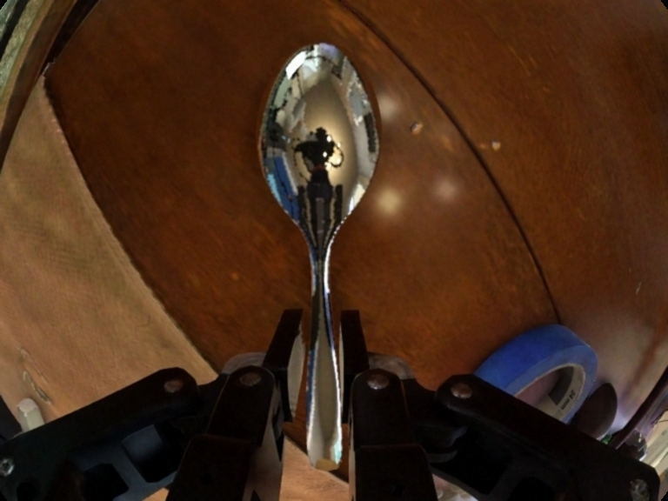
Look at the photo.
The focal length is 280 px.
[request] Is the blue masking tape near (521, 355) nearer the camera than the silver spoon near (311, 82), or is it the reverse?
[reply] the silver spoon
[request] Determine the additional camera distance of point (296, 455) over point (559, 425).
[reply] 132 mm
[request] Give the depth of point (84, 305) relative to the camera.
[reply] 135 mm
